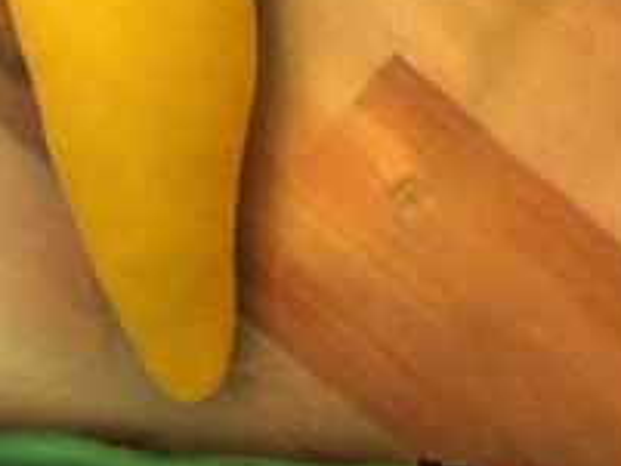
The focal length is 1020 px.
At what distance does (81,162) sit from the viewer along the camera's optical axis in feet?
0.545

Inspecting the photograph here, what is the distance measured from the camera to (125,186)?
0.547 feet

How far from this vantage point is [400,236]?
0.204m

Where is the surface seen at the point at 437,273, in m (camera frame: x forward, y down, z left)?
(0.206, 0.008, -0.025)

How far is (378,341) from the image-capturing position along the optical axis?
0.681 ft

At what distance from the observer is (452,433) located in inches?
8.40

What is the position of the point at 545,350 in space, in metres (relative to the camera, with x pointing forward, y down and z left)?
(0.212, 0.024, -0.047)

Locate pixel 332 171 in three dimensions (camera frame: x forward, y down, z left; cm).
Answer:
(20.0, -1.2, -0.4)

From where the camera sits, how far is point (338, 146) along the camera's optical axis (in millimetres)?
199

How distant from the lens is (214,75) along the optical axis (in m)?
0.167

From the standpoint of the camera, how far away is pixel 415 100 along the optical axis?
199 millimetres

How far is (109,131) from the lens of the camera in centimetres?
16.3
